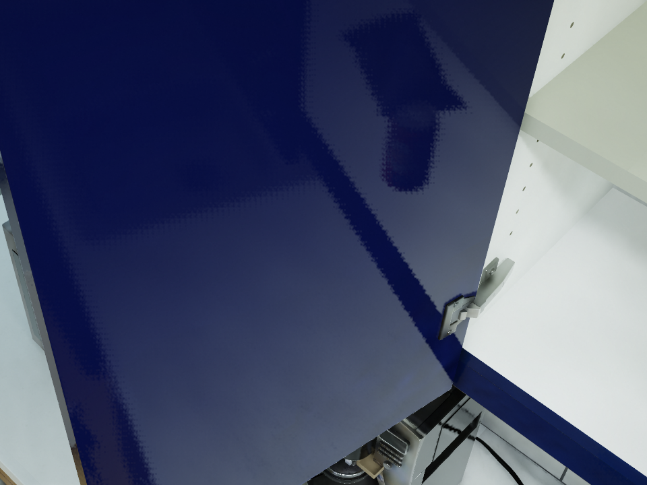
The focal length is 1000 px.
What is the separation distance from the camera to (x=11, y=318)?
1.87m

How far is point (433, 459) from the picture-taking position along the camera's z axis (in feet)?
4.74

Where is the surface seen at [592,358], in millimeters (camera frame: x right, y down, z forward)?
(287, 124, 1084)

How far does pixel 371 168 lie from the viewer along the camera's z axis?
740mm

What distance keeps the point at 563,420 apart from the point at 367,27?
0.56 metres

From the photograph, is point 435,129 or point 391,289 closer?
point 435,129

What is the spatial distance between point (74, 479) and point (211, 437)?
89.0 centimetres

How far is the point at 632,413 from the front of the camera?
1040 millimetres

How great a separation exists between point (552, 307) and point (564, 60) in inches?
13.77

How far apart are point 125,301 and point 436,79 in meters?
0.27

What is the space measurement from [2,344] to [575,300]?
1.12 meters

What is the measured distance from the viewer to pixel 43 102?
0.51 meters

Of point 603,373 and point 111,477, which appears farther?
point 603,373

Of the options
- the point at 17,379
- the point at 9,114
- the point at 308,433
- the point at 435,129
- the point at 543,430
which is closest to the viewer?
the point at 9,114

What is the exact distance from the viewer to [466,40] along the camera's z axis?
0.71 m

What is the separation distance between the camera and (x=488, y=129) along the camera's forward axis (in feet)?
2.66

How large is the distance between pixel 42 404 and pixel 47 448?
9.0 centimetres

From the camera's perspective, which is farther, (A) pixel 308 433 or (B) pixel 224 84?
(A) pixel 308 433

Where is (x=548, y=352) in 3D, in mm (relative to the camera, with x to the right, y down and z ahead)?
(242, 118, 1086)

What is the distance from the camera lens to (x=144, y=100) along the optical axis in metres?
0.55

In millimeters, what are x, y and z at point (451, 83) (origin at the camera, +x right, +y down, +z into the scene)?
(94, -116, 735)

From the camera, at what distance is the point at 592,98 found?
2.802 feet

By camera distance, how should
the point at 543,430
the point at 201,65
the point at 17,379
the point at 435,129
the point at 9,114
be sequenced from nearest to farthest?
the point at 9,114
the point at 201,65
the point at 435,129
the point at 543,430
the point at 17,379
